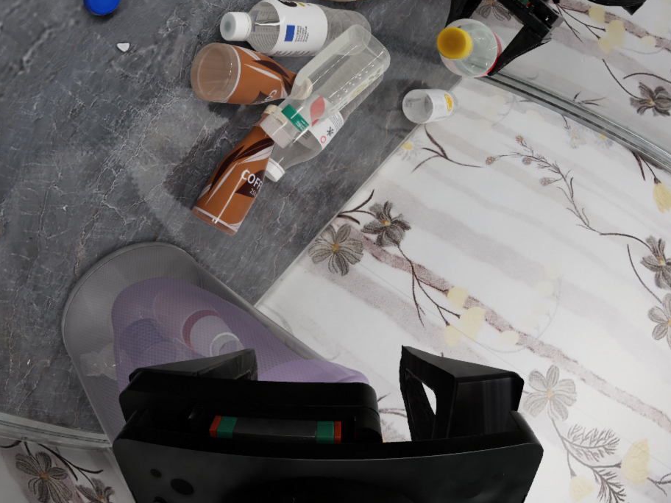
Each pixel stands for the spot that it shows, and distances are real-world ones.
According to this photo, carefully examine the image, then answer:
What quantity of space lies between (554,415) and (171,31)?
744 millimetres

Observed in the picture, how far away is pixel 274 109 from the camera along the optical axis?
17.24 inches

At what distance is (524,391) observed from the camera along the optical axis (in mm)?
558

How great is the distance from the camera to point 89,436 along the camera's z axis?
0.502 meters

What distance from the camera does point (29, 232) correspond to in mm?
291

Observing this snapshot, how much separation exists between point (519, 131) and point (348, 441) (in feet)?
2.890

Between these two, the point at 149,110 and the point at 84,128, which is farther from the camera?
the point at 149,110

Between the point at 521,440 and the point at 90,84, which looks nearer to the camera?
the point at 521,440

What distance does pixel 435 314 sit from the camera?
655mm

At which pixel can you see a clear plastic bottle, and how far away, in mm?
[360,48], 372 mm

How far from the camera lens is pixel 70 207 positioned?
0.319 meters

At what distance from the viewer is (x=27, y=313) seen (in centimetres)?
32.2

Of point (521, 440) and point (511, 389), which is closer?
point (521, 440)

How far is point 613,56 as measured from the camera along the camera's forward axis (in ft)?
1.920

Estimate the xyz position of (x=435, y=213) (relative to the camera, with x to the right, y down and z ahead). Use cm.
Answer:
(19.9, -7.5, 74.2)

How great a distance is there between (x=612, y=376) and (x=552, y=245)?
0.898 feet

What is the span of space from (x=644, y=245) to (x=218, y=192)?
2.556ft

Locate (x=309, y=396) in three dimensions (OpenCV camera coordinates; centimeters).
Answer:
(-0.7, 3.6, 9.1)
